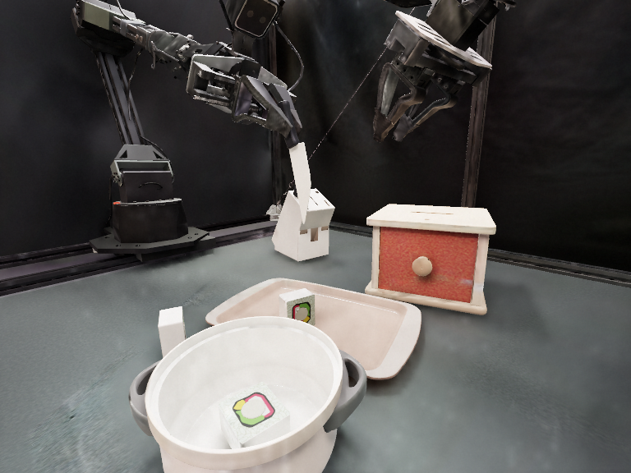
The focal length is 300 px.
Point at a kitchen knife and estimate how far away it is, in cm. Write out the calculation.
Position in the image: (297, 160)
Endpoints: (285, 100), (308, 203)
Apparent span = sqrt((308 - 285)^2 + (203 - 100)^2) = 106 px
True span: about 12.0 cm
Depth = focal length * true span / apparent span = 300 * 12.0 / 106 = 34.0 cm
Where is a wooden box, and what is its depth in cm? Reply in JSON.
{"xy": [447, 259], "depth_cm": 36.6}
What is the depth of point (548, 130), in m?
0.484
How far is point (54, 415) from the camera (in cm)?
22.4
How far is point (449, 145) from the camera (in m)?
0.595
